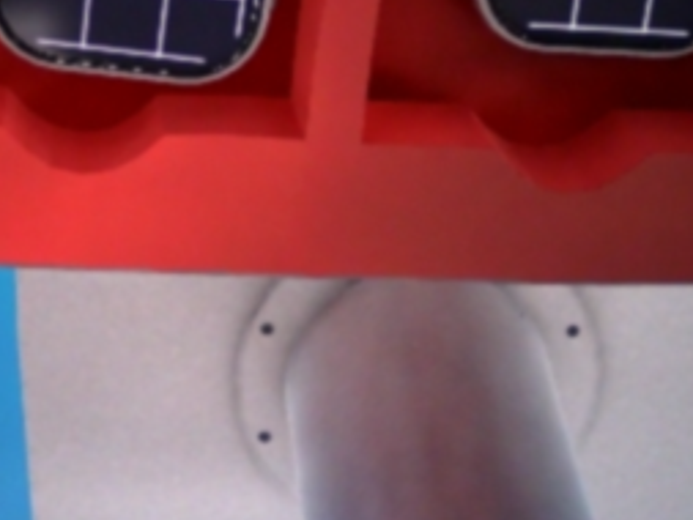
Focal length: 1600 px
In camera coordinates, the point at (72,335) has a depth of 1091 mm.
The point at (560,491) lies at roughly 888 mm from the camera.
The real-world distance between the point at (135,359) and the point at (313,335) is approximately 131 mm.
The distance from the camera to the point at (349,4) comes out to 226 mm.
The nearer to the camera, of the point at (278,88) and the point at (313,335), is the point at (278,88).
